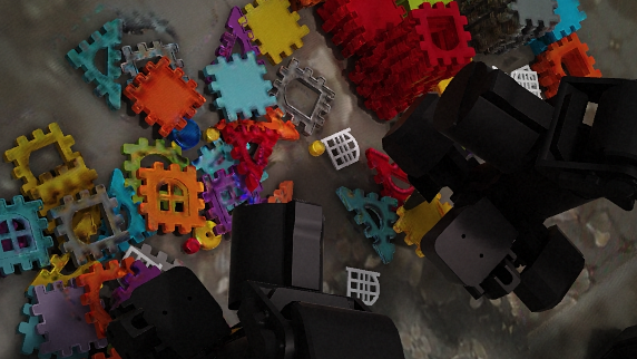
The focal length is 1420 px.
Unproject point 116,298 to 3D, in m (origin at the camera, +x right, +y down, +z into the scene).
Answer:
(-0.147, 0.086, 1.036)

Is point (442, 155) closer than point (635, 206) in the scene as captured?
Yes

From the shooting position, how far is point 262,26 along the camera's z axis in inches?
46.56

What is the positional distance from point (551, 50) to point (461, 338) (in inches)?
11.47

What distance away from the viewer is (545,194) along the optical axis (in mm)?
1005

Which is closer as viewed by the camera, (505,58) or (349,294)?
(349,294)

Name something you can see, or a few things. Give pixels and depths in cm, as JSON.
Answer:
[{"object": "gray block", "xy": [525, 5], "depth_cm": 125.2}, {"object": "yellow notched toy block", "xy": [47, 194], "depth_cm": 103.9}, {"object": "purple gable tile", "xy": [235, 35], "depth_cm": 116.8}]

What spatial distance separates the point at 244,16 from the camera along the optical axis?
3.859 ft

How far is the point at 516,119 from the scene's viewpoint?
0.968 m

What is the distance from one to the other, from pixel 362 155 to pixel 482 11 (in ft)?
0.611

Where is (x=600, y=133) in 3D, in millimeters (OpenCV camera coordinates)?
(187, -31, 942)

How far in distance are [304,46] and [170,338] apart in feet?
1.294

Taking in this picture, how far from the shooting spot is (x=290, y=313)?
78.4 cm

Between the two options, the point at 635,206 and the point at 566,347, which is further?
the point at 635,206

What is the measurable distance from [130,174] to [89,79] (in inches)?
3.10

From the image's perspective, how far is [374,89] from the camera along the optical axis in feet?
3.952

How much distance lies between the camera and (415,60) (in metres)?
1.157

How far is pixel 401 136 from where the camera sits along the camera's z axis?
3.483 feet
